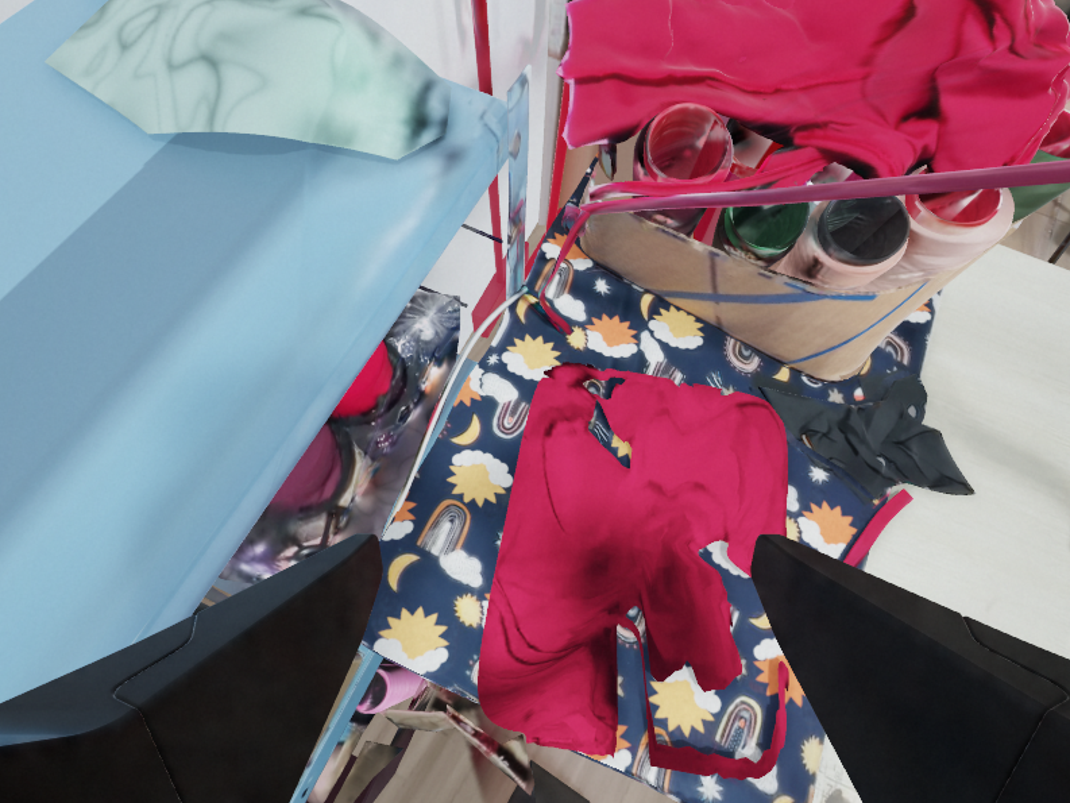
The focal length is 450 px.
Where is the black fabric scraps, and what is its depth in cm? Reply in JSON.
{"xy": [856, 440], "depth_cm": 34.1}
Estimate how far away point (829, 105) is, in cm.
26.2
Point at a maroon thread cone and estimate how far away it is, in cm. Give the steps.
Location: (676, 142)
Endpoints: (635, 143), (732, 143)
Apparent size = 732 − 635 = 97 px
Actual size ≈ 5.4 cm
Depth = focal length × actual size / apparent size = 450 × 5.4 / 97 = 25.1 cm
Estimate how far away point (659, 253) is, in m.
0.320
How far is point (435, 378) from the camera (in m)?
0.416
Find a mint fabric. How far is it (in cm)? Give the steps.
Location: (309, 81)
Endpoints: (68, 38), (441, 77)
Apparent size = √((441 − 68)² + (77 − 38)²) = 375 px
Actual size ≈ 20.1 cm
Depth = focal length × actual size / apparent size = 450 × 20.1 / 375 = 24.1 cm
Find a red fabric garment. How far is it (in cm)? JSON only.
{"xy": [541, 625], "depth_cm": 28.8}
